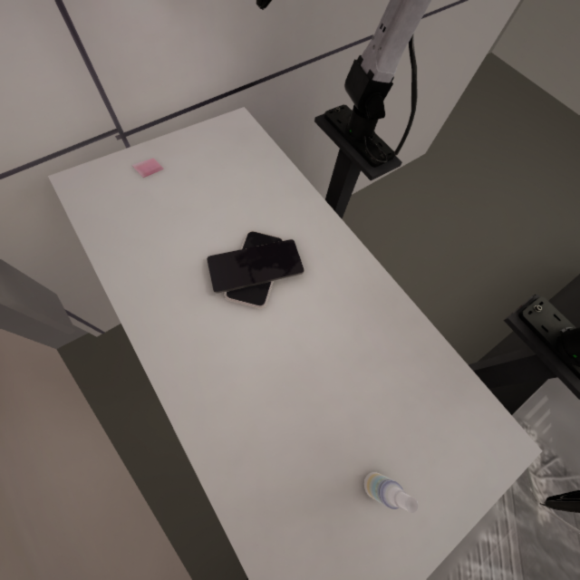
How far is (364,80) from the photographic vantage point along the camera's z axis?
1.899 feet

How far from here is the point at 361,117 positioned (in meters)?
0.66

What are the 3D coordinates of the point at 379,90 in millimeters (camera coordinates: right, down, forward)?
(178, -398, 597)

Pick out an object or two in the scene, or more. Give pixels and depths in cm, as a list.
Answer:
- small bottle [376,488]: 39.1 cm
- black phone [223,276]: 53.0 cm

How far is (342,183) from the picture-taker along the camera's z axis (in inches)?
32.24

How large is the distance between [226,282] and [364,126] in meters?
0.47

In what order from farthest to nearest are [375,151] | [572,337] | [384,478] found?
[375,151]
[572,337]
[384,478]

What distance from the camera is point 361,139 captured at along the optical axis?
0.70m

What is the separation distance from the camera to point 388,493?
368 millimetres

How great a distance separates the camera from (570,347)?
51.6 cm

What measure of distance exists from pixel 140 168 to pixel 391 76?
1.765 ft

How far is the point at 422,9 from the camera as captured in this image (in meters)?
0.50

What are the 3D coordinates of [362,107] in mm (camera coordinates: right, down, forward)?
(149, -377, 619)

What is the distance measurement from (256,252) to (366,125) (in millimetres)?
394

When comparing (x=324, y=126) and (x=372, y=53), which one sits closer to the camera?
(x=372, y=53)

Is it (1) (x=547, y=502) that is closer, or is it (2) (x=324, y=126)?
(1) (x=547, y=502)

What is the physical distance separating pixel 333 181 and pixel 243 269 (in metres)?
0.46

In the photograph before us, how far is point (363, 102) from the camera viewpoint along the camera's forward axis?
2.003ft
